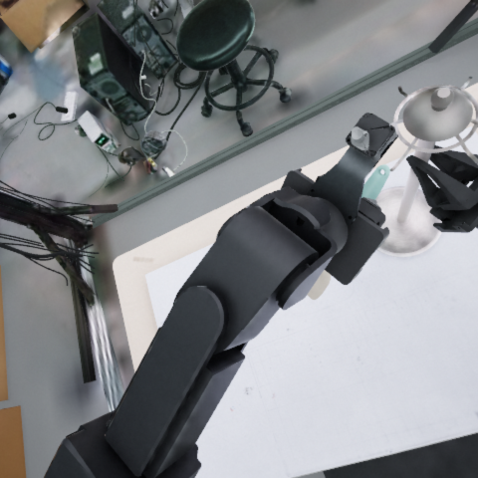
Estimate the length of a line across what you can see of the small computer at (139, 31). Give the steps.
True span ≈ 14.7 cm
Endpoints: (127, 42), (151, 22)
Span in the image = √((151 - 127)² + (42 - 22)²) = 31 px
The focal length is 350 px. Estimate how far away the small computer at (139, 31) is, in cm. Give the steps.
Depth = focal length · true span / span in the image = 350 · 14.7 / 31 = 166.0 cm
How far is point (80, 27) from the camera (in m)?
1.71
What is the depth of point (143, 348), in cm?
88.3
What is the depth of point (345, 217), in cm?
29.7
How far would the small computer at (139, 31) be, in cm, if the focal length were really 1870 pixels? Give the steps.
Depth = focal length · true span / span in the image = 1870 · 14.7 / 31 = 886.7 cm
